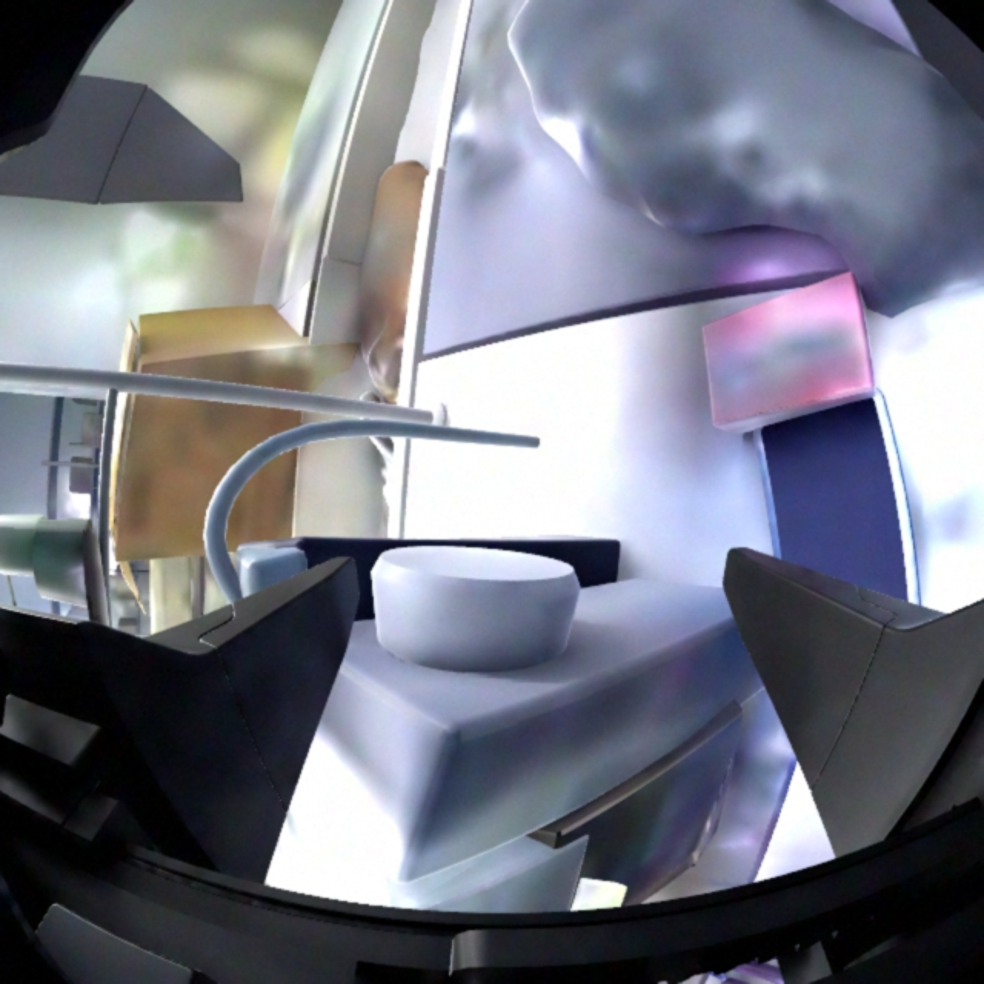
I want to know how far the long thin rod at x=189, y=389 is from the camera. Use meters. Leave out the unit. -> 0.328
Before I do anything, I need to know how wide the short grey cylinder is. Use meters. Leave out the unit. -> 0.062
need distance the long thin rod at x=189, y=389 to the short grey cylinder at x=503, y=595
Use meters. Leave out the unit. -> 0.317
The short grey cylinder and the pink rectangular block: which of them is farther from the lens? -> pink rectangular block
